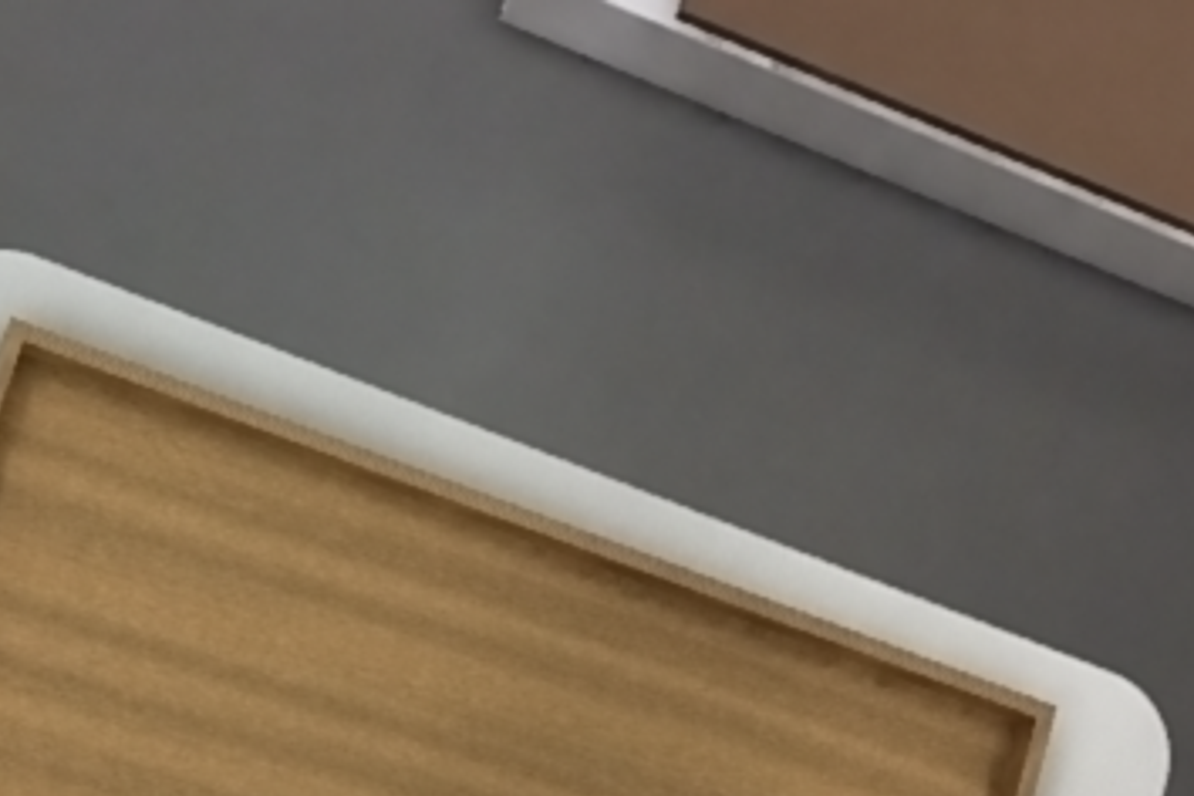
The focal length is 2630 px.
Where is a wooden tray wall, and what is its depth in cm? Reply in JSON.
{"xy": [301, 443], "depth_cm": 110.6}
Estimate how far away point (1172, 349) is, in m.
2.11
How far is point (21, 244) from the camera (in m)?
1.93
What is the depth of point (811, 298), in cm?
205.5
